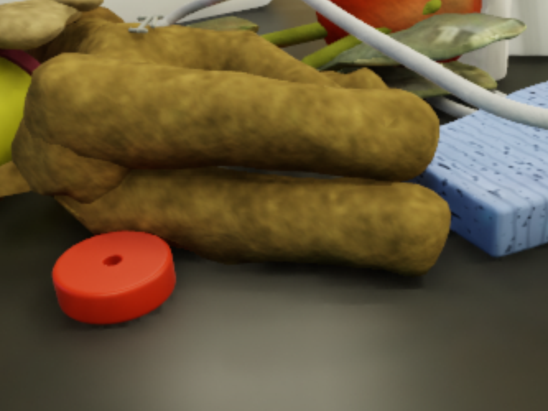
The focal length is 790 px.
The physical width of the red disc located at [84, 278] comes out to 3.3 centimetres.
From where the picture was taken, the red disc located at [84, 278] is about 22.2 centimetres away.
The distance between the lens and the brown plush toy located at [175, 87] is 22.8 centimetres.
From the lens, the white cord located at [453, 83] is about 23.6 centimetres away.
